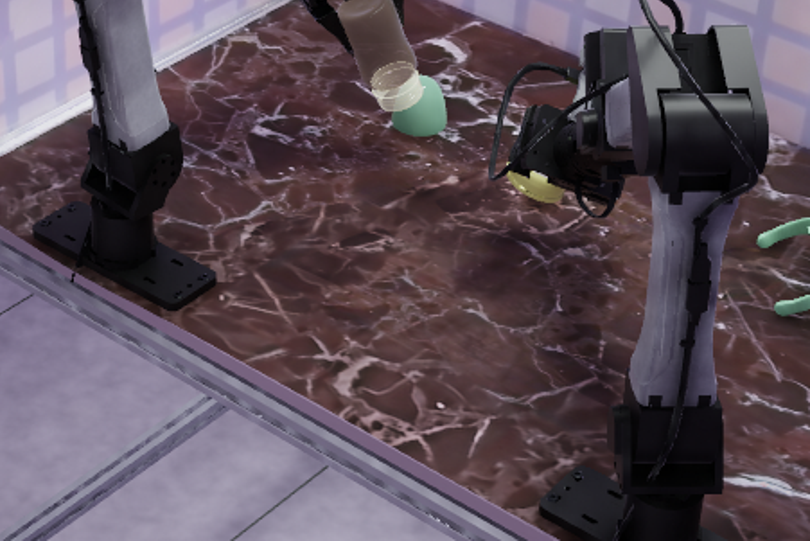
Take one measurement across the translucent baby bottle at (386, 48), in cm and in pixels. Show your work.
Actual span ≈ 5.8 cm
Opposite edges: (355, 62), (407, 40)
Apparent span = √((407 - 355)² + (62 - 40)²) = 56 px
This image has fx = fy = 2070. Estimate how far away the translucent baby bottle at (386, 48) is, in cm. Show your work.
Distance from the camera = focal length × actual span / apparent span = 2070 × 5.8 / 56 = 214.4 cm
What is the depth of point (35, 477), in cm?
290.7
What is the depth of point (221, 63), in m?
2.411
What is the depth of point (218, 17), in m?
2.585
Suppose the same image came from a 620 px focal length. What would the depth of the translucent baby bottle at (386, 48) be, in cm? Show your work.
Distance from the camera = focal length × actual span / apparent span = 620 × 5.8 / 56 = 64.2 cm
